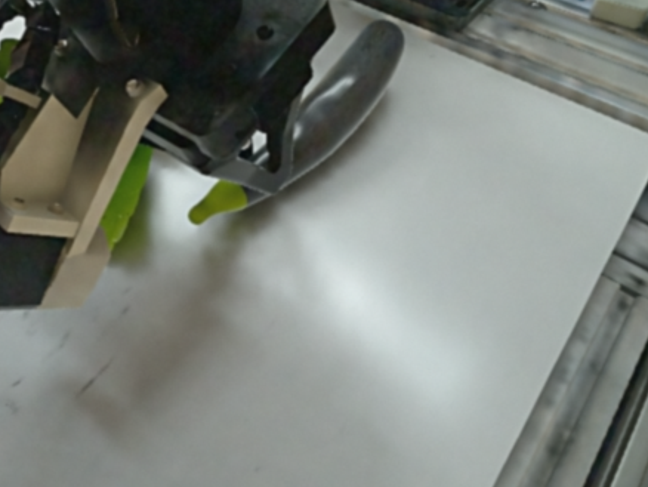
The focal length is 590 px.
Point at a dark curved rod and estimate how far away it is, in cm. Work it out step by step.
Position in the image: (352, 80)
Edges: (315, 86), (359, 125)
Apparent size = √((359 − 315)² + (125 − 86)²) = 59 px
Actual size ≈ 3.0 cm
Depth = focal length × actual size ÷ apparent size = 590 × 3.0 ÷ 59 = 30.0 cm
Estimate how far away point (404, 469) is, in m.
0.22
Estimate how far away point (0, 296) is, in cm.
18.9
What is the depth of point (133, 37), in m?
0.17
